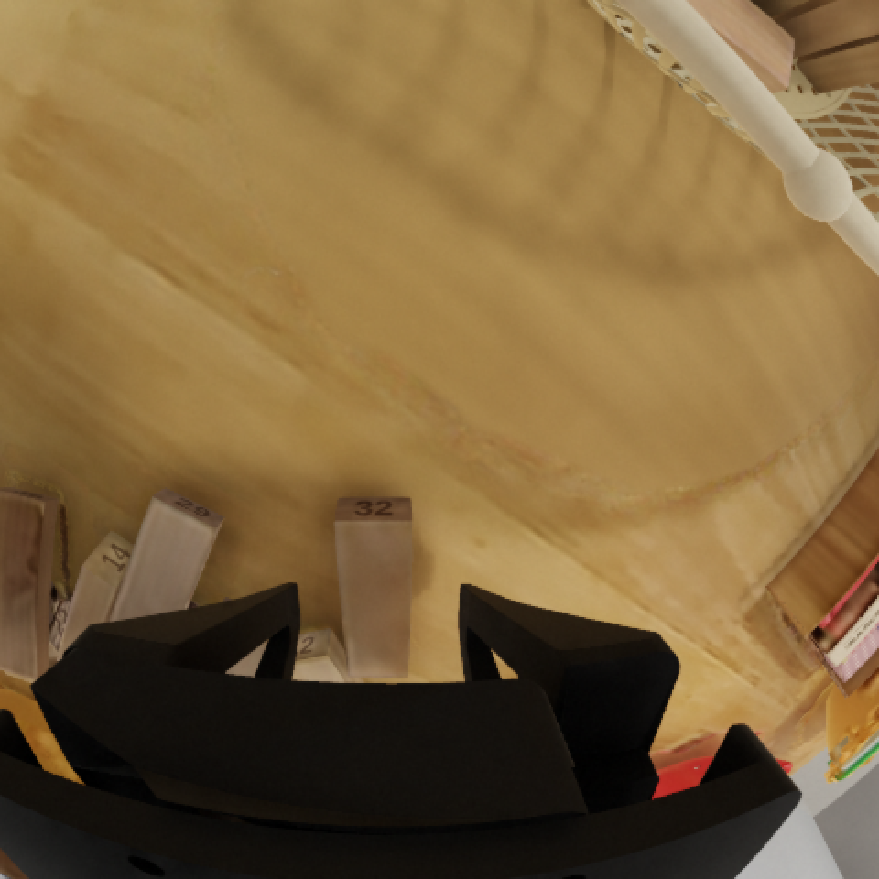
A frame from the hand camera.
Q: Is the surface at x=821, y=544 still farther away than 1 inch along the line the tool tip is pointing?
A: No.
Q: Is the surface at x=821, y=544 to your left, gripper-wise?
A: No.
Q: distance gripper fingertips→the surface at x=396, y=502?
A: 31 millimeters.
